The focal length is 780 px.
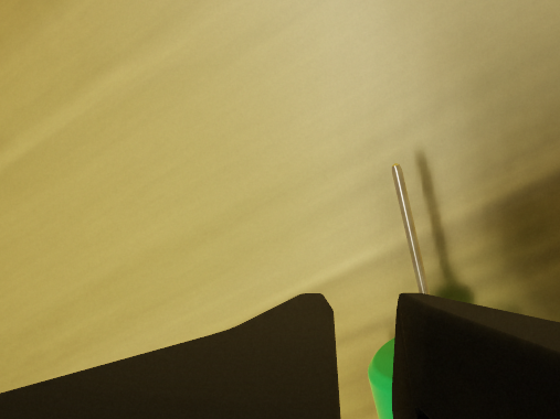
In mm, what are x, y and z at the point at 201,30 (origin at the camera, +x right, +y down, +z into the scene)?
(-17, -38, 165)

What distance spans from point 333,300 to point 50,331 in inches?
3.04

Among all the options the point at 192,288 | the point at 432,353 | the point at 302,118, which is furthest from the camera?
the point at 192,288

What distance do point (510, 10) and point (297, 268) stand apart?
0.070m

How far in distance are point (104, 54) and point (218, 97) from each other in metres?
0.028

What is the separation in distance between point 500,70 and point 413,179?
0.091 ft

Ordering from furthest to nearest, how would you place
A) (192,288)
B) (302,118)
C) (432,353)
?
(192,288), (302,118), (432,353)

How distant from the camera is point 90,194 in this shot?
0.607 ft

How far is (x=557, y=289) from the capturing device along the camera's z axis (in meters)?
0.159

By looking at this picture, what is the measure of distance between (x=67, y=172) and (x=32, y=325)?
0.148 feet

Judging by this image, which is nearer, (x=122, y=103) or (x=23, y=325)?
(x=122, y=103)

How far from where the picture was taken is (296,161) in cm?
16.7

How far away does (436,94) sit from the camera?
15.4 centimetres

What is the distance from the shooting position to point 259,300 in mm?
180

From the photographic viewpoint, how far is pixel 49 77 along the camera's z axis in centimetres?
17.9

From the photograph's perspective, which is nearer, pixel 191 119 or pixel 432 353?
pixel 432 353

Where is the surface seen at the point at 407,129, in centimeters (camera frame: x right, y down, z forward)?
(2.6, -1.6, 15.8)

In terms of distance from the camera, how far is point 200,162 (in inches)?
6.85

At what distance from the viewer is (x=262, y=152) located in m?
0.169

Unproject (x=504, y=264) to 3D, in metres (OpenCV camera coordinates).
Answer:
(0.047, 0.011, 0.160)

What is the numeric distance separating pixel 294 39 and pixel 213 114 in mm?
25

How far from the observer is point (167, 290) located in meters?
0.187
